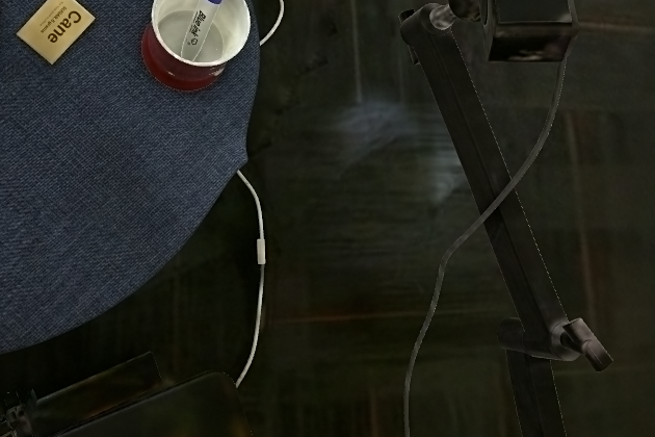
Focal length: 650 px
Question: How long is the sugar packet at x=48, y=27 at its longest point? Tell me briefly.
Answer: Looks like 6.7 centimetres.

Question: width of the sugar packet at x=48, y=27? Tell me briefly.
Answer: 4.7 centimetres wide.

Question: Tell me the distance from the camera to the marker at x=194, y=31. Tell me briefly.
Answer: 63.9 centimetres.

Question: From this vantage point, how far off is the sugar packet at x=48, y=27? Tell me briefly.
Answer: 65.0 centimetres or so.

